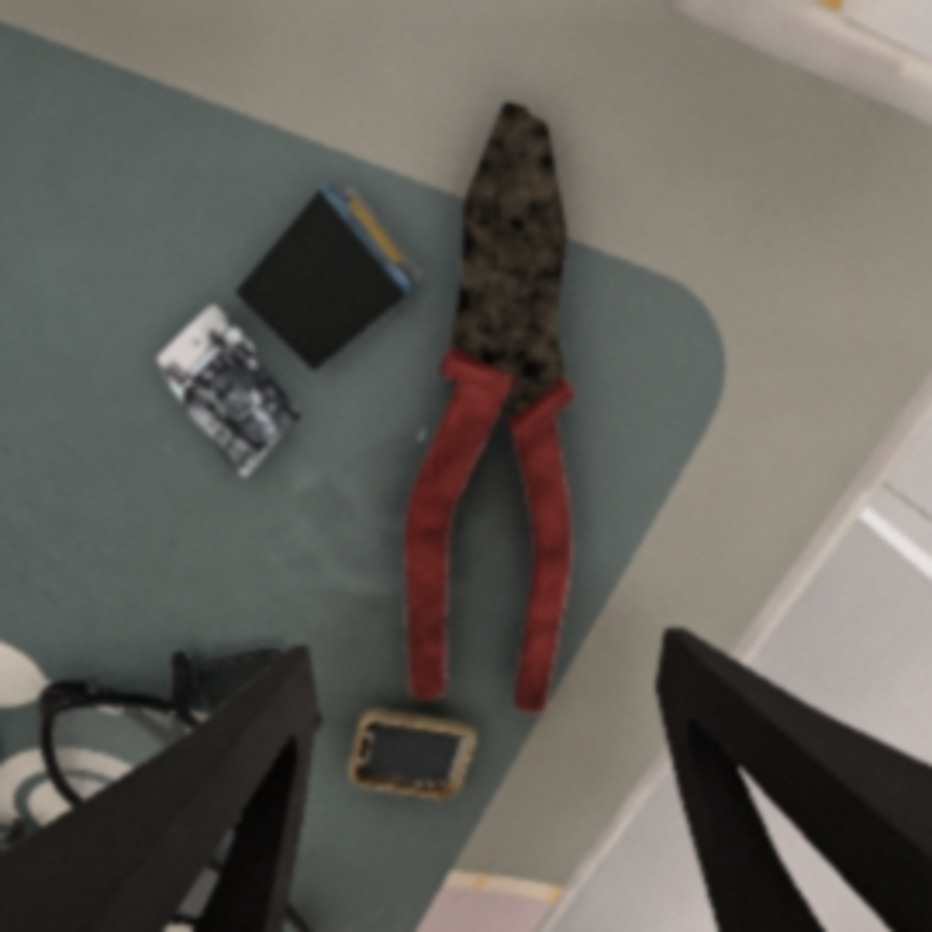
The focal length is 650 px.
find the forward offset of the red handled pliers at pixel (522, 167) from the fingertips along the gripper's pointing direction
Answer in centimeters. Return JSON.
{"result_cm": 8}
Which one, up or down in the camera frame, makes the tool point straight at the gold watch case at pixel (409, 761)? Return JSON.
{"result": "down"}
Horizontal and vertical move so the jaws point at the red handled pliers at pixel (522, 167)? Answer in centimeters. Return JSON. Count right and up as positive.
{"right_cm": 1, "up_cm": 8}
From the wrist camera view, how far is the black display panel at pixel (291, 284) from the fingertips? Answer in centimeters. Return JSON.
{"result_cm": 11}
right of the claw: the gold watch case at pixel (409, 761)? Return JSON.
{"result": false}
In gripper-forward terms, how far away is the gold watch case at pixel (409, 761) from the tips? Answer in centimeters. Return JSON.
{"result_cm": 8}
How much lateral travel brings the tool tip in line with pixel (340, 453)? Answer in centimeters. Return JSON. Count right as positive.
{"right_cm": -4}
